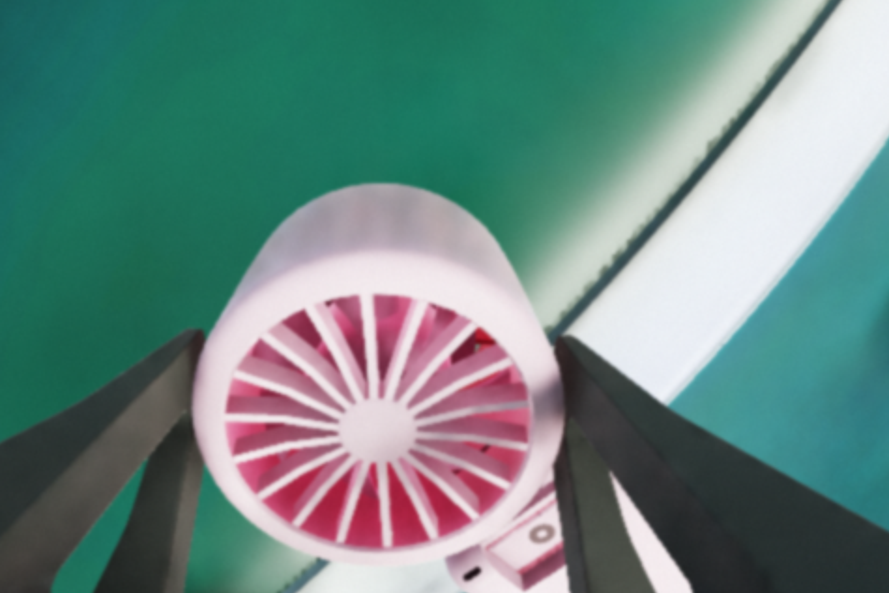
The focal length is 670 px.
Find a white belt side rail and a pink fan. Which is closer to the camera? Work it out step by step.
White belt side rail: at (680, 298), depth ≈ 25.2 cm
Pink fan: at (337, 371), depth ≈ 10.9 cm
Compare the depths: 10.9 < 25.2
Closer: pink fan
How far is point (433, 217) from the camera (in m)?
0.116
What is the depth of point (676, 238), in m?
0.249
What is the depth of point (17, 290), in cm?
27.4
